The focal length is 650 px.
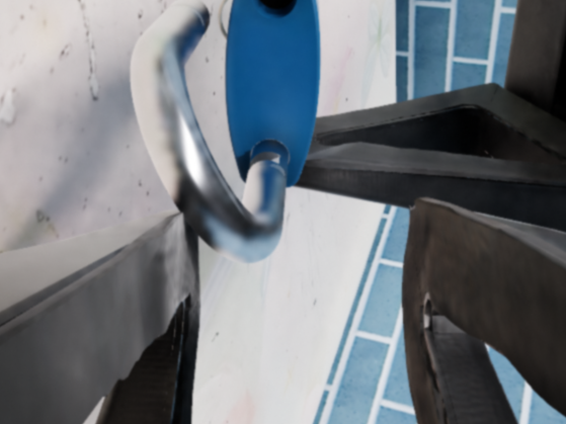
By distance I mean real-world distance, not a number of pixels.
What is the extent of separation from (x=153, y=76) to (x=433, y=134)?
0.312ft

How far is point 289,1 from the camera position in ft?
0.33

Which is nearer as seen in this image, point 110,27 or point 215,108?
point 110,27

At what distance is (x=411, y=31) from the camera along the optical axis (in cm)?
67.7

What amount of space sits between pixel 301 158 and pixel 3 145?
0.10 metres

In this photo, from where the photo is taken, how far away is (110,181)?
218 millimetres

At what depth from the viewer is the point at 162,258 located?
0.06 meters

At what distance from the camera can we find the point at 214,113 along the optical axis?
0.927 feet

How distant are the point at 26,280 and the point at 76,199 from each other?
0.567 ft

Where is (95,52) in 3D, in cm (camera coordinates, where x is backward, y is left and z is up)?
(-19.8, 5.8, 4.9)

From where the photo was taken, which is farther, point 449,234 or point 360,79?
point 360,79

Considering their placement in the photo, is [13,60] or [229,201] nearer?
[229,201]

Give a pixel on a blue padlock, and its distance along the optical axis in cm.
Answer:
[263,48], 9.9 cm

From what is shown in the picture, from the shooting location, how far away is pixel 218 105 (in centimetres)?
28.5

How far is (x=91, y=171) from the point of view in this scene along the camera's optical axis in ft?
0.68

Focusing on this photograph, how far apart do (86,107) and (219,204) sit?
143 millimetres

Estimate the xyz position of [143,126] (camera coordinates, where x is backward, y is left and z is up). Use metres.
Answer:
(-0.069, 0.015, 0.009)

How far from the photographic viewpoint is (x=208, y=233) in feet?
0.23
